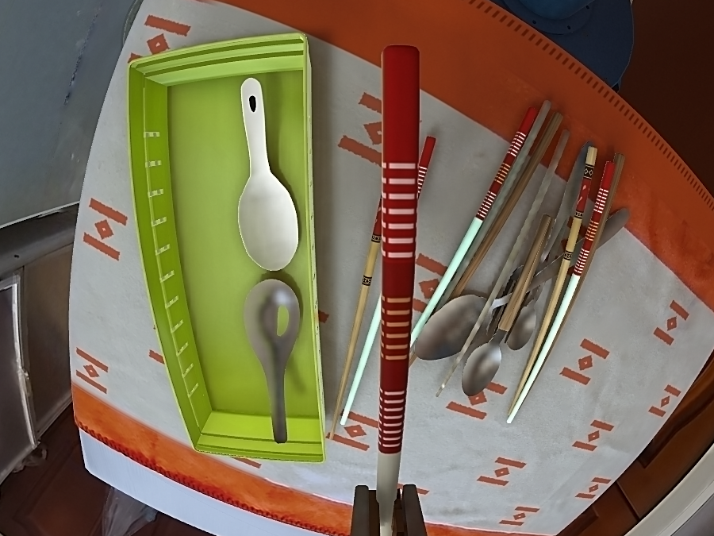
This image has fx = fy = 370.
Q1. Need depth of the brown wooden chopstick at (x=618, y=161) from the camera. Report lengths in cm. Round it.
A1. 21 centimeters.

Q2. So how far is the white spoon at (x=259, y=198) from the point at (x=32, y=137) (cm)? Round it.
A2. 61 centimeters.

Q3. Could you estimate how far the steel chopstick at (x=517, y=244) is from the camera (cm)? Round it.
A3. 24 centimeters.

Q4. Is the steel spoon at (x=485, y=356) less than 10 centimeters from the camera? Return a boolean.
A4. False

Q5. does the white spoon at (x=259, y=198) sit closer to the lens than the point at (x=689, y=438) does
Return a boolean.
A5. True

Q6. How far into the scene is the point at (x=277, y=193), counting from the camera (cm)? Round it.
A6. 24 centimeters.

